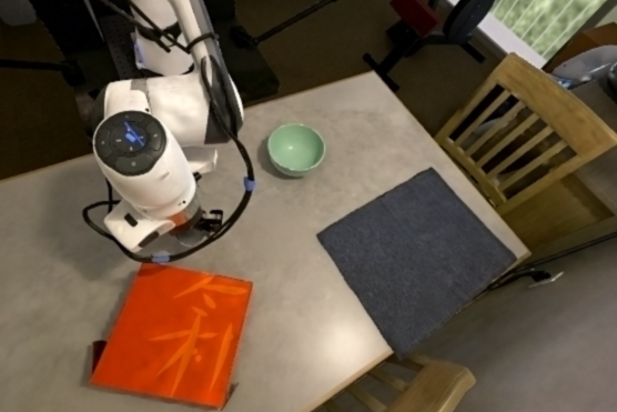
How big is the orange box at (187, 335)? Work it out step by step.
Physical size ≈ 21.6 cm
Endpoints: (116, 322), (239, 346)
Size in the image = sqrt((239 - 116)^2 + (346 - 322)^2) = 125 px
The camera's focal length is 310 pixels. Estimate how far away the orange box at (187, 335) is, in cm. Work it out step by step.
Distance from the camera = focal length * physical size / size in the image = 310 * 21.6 / 125 = 53.6 cm
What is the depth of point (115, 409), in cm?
55.5
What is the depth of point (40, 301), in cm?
62.0
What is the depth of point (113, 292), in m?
0.646
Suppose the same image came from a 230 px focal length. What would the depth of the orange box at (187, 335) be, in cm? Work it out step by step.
Distance from the camera = focal length * physical size / size in the image = 230 * 21.6 / 125 = 39.7 cm
